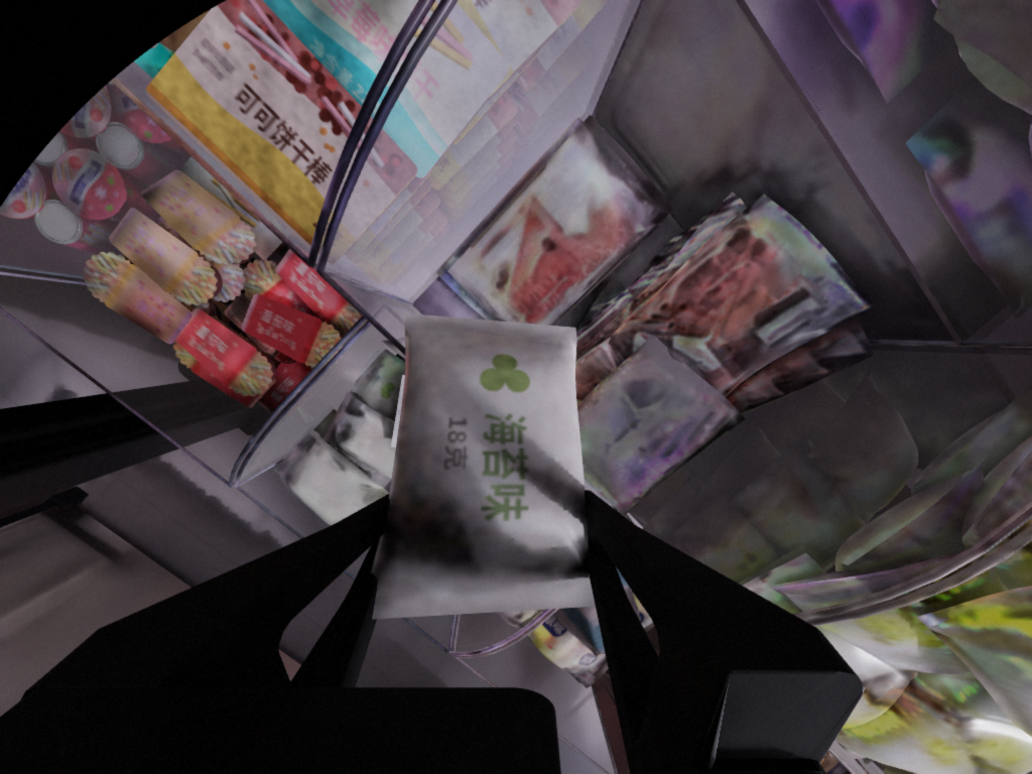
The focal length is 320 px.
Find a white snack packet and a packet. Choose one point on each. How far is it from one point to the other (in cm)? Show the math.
White snack packet: at (448, 519), depth ≈ 9.9 cm
Packet: at (623, 456), depth ≈ 27.3 cm
Gap across the image ≈ 11.5 cm
Depth gap = 27.3 − 9.9 = 17.4 cm
Straight-line distance = √(gap across the image² + depth gap²) = √(11.5² + 17.4²) = 20.9 cm
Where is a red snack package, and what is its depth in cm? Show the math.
Pixel: (234, 349)
Edges: (212, 374), (241, 335)
Apparent span = √((241 − 212)² + (374 − 335)²) = 49 px
Real span ≈ 5.8 cm
Depth = focal length × real span ÷ apparent span = 320 × 5.8 ÷ 49 = 37.9 cm
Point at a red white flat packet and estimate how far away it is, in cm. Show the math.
Pixel: (619, 213)
Edges: (485, 309), (633, 161)
Apparent span = √((633 − 485)² + (309 − 161)²) = 209 px
Real span ≈ 17.7 cm
Depth = focal length × real span ÷ apparent span = 320 × 17.7 ÷ 209 = 27.1 cm
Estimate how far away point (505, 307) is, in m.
0.287
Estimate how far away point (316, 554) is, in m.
0.071
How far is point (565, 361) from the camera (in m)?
0.135
